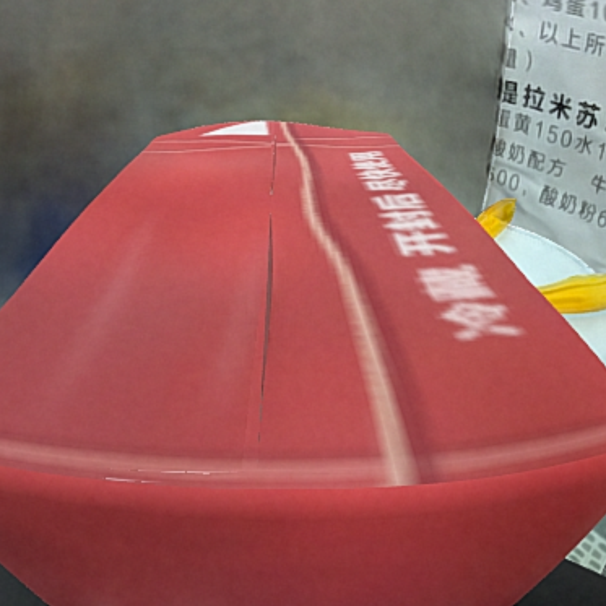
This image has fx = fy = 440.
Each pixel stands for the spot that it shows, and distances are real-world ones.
1. What is the direct line distance between the spot at (260, 169) and the spot at (93, 481)? No need to be exact. Don't use digits.
Three inches
2. What is the direct line distance between the spot at (301, 588) and the spot at (77, 47)? No need to be exact. Don't use digits.
Eleven inches
3. What is the direct line distance between the spot at (161, 108) and the spot at (272, 257)? No need to be exact. Don't use digits.
Ten inches
4. Could you check which is nearer to the camera, the spot at (93, 481) or the spot at (270, 41)?
The spot at (93, 481)
5. What distance is the spot at (272, 257) from the camera at? No need to be exact. Don't use digits.
Two inches
6. Please report the distance between the lens and the spot at (161, 108). No need to be exact. Don't use digits.
Ten inches
